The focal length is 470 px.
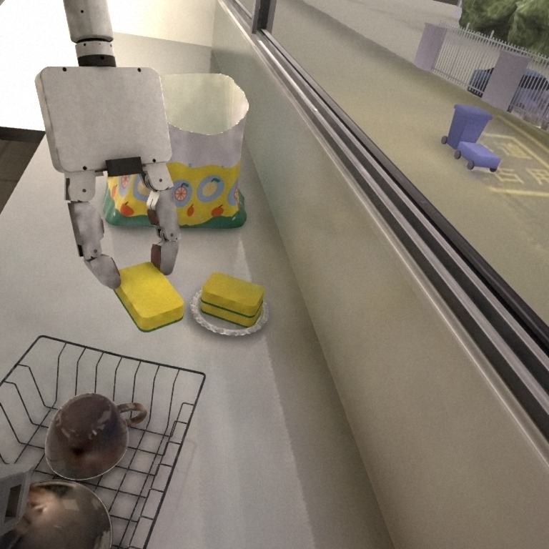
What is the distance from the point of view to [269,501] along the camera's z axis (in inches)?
24.65

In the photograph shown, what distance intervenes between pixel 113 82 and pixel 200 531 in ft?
1.911

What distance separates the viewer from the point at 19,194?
3.749ft

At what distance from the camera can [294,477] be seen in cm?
66.2

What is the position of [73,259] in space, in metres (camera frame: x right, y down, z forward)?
(-0.419, -0.031, 0.971)

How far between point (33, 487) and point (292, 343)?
0.475m

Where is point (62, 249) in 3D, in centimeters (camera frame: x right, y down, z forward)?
(-45.2, -5.4, 99.5)

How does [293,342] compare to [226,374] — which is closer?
[226,374]

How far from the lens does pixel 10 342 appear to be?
76.6cm

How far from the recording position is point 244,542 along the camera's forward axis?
1.897 feet

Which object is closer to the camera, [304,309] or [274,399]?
[274,399]

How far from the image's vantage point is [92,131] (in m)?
0.602

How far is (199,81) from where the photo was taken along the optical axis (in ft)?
3.747

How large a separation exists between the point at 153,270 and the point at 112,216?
455 mm

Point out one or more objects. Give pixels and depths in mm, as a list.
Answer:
- black wire rack (164, 492): 521 mm
- scalloped plate (205, 322): 854 mm
- brown cup (99, 437): 582 mm

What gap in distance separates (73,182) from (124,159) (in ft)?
0.231

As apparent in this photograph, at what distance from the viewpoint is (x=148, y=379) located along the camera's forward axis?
0.754 m

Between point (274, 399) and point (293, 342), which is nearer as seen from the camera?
point (274, 399)
